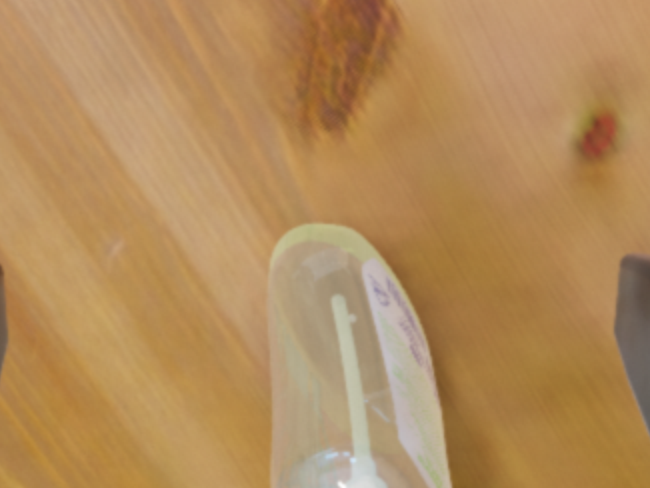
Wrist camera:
The clear pump bottle at (371, 377) lies at roughly 30.7 cm from the camera.
Along the camera's viewing axis, the point at (605, 423) is 41.3 cm out.
From where the picture was taken, the point at (619, 303) is about 17.4 cm away.
The clear pump bottle at (371, 377) and the point at (233, 231) are 9.4 cm apart.
The point at (233, 231) is at a depth of 38.5 cm.
The point at (113, 255) sits 38.7 cm from the camera.
